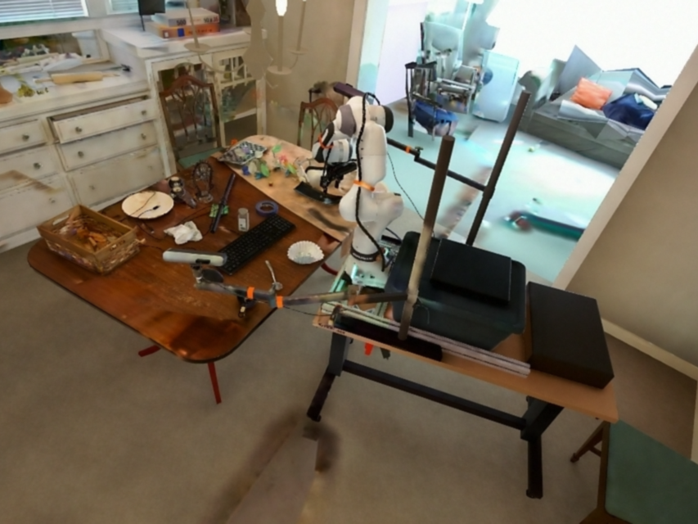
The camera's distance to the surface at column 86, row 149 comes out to 2.9 meters.
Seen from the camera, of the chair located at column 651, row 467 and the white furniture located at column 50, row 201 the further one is the white furniture.
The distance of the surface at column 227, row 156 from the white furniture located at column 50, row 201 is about 1.3 meters.
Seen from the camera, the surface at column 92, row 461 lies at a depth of 1.9 meters.
